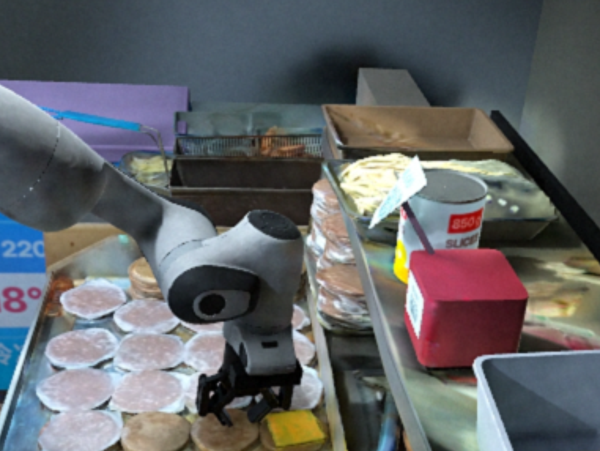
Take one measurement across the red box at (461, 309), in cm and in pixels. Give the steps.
True size ≈ 13.2 cm
Edge pixels: (405, 309), (525, 309)
Apparent size = 525 - 405 = 120 px
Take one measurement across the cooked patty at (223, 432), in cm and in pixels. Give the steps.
True size ≈ 9.7 cm
Edge pixels: (190, 432), (259, 432)
Apparent size = 259 - 190 = 69 px
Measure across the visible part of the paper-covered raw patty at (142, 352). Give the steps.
True size ≈ 11.2 cm
Edge pixels: (116, 352), (187, 352)
Apparent size = 187 - 116 = 71 px
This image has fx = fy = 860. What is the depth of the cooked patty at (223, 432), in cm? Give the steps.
Distance from the camera = focal length · true size / apparent size = 860 · 9.7 / 69 = 120.9 cm
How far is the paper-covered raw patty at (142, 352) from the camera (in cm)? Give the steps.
Distance from the camera = focal length · true size / apparent size = 860 · 11.2 / 71 = 135.7 cm
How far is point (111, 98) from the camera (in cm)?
257.8
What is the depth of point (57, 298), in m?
1.533
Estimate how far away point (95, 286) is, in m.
1.552
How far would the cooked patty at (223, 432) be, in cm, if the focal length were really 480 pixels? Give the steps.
Distance from the camera = focal length · true size / apparent size = 480 · 9.7 / 69 = 67.5 cm
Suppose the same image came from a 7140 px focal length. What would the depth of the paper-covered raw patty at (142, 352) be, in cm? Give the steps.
Distance from the camera = focal length · true size / apparent size = 7140 · 11.2 / 71 = 1126.3 cm
